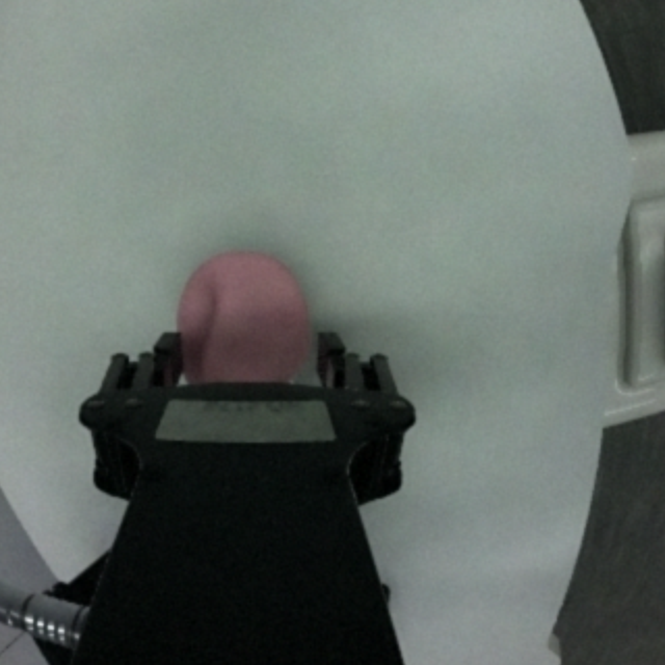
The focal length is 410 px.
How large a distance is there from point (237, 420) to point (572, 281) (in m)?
0.158

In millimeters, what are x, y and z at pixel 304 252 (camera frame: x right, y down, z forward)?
(-13, -37, 186)

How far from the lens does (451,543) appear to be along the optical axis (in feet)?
0.746

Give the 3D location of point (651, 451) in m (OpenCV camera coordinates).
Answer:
(0.964, 0.382, 0.932)

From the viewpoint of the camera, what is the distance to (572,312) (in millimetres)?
171

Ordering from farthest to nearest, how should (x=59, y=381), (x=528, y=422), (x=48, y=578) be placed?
(x=48, y=578) → (x=59, y=381) → (x=528, y=422)

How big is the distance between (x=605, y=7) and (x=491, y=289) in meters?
1.036

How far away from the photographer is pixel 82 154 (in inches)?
7.50

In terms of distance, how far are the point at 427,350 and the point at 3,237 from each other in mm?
300

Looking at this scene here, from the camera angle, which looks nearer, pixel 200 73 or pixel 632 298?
pixel 200 73

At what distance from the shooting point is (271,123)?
0.552 ft

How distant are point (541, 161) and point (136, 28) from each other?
0.724ft

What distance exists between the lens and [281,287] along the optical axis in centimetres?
16.8

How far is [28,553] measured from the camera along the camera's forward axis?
375 millimetres

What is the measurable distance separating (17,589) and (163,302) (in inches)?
7.17

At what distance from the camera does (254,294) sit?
6.39 inches

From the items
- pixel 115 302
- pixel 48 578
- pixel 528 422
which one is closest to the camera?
pixel 528 422

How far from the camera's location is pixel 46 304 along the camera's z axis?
0.233 m

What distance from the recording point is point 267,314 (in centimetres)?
16.5

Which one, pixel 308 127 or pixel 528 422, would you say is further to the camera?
pixel 528 422

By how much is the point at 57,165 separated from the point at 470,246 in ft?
0.799

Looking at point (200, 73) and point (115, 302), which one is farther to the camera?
point (115, 302)

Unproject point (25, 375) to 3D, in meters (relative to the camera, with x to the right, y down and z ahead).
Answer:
(-0.246, 0.044, 0.263)
